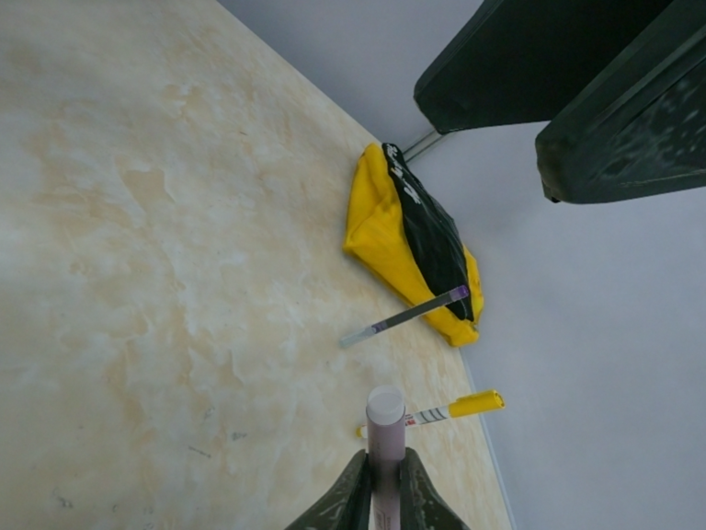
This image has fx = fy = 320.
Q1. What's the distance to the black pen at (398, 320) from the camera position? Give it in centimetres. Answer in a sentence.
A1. The black pen at (398, 320) is at a depth of 29.0 cm.

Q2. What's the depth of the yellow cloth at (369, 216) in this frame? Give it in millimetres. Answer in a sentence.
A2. The yellow cloth at (369, 216) sits 401 mm from the camera.

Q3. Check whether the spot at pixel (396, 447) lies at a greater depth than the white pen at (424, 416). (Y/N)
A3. N

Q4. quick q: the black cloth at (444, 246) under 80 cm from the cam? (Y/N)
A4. Y

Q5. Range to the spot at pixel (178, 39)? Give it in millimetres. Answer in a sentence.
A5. The spot at pixel (178, 39) appears at a camera distance of 353 mm.

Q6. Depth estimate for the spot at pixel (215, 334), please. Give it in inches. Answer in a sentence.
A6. The distance from the camera to the spot at pixel (215, 334) is 9.7 in.

